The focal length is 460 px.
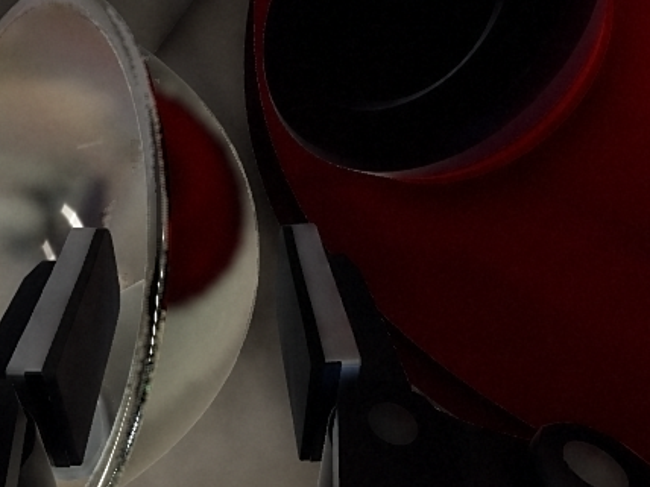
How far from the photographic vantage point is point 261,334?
0.171 m

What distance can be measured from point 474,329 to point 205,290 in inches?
2.48

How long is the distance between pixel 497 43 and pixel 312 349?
58mm

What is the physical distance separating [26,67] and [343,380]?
0.190 metres

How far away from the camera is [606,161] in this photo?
0.116m

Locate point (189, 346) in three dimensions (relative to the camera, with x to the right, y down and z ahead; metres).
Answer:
(-0.035, 0.025, 0.111)

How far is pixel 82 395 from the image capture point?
0.065 m

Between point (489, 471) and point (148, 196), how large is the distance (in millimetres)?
75

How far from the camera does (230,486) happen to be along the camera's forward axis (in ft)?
0.579

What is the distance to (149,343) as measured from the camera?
0.091 meters

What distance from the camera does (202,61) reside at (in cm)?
19.5

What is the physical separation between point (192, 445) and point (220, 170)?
122mm

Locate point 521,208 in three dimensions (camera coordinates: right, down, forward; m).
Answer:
(0.042, -0.009, 0.118)

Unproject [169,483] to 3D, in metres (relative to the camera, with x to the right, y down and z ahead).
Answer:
(-0.068, 0.101, 0.194)

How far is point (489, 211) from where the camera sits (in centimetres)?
12.0

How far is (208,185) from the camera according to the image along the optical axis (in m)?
0.117

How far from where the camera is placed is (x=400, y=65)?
0.096 metres

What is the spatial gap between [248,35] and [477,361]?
5.04 inches
